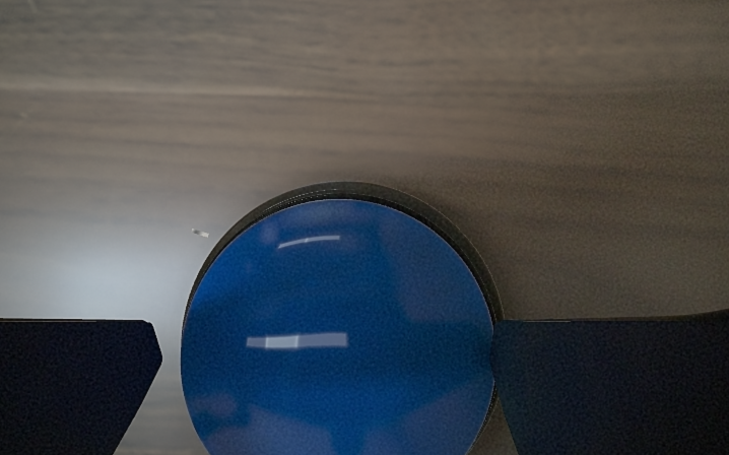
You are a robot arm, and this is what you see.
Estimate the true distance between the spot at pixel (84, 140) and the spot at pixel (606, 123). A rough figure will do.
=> 16 centimetres
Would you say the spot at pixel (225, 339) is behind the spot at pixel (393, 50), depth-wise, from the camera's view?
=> nope
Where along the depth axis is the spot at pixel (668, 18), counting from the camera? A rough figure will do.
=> 15 centimetres
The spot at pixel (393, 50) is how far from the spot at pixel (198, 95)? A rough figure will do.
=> 6 centimetres
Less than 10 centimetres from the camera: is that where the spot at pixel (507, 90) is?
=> nope
